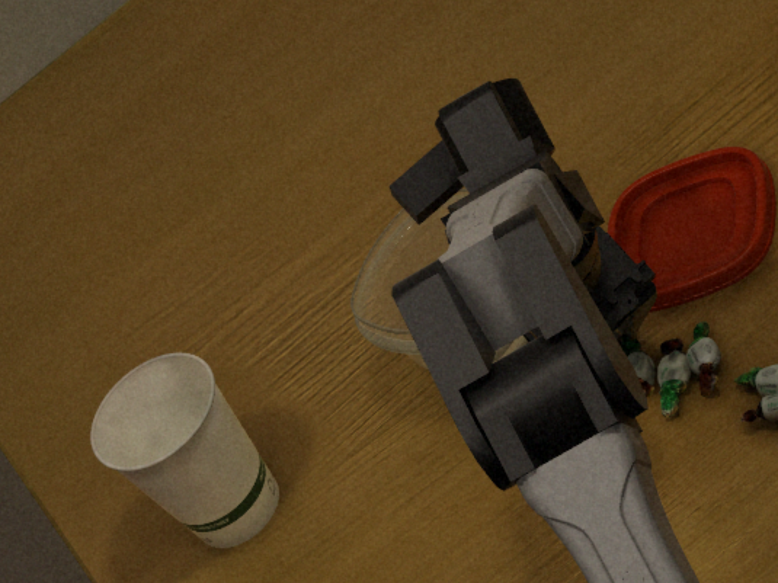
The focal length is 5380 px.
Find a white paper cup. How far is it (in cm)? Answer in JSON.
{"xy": [186, 422], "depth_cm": 342.5}
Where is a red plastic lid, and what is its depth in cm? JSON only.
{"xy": [662, 224], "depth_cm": 339.5}
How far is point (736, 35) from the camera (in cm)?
348.2
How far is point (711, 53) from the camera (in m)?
3.483
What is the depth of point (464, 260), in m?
2.898
